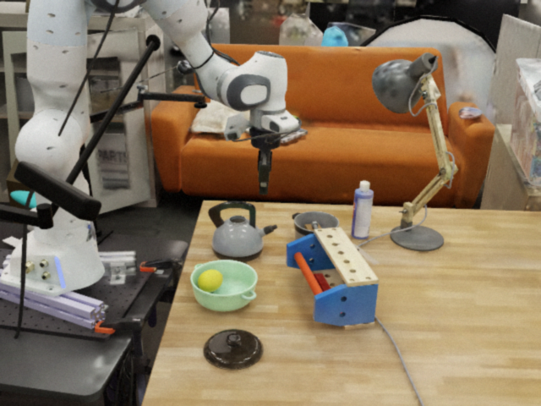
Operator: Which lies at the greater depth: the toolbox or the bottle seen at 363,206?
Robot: the bottle
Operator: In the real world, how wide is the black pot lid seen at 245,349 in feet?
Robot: 0.4 ft
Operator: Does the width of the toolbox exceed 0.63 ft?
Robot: no
